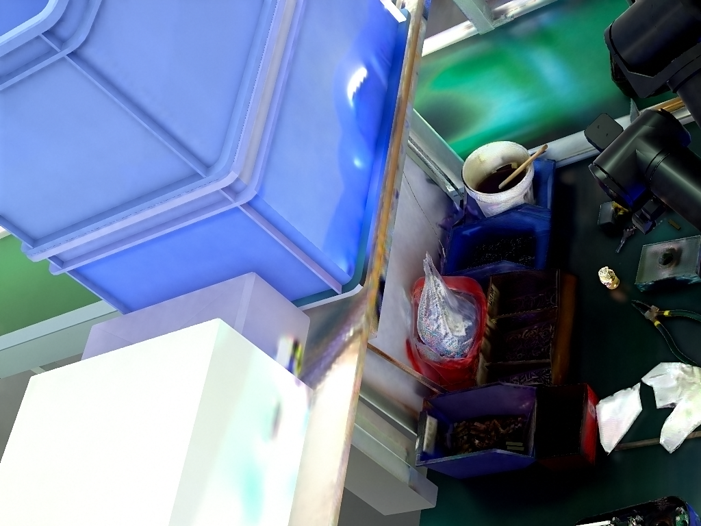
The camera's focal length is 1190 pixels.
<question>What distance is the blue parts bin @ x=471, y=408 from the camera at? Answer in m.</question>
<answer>1.97</answer>
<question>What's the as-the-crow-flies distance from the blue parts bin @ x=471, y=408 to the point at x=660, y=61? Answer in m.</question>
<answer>0.73</answer>
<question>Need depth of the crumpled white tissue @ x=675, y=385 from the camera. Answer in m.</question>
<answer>1.80</answer>
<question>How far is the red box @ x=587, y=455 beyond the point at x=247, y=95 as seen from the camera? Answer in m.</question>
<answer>0.33</answer>
